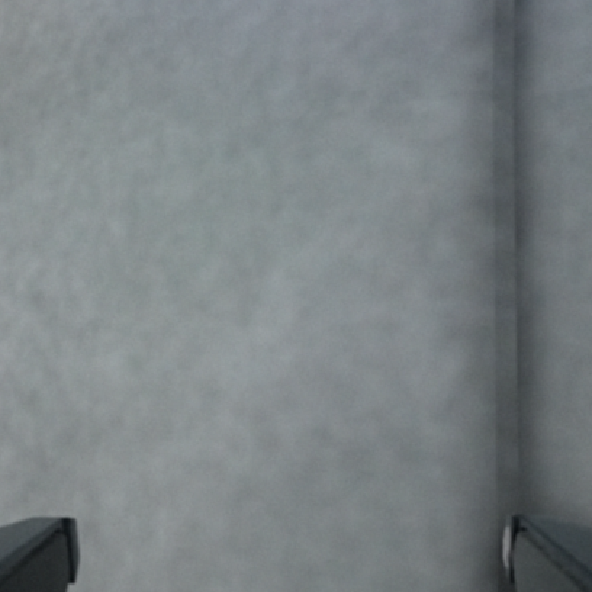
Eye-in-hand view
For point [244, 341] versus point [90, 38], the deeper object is point [90, 38].
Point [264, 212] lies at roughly 9.5 centimeters from the camera.
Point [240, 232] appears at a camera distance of 9.6 centimeters.
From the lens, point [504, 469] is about 7.8 centimeters away.
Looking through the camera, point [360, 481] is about 8.4 centimeters away.
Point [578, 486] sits 7.8 centimeters from the camera.
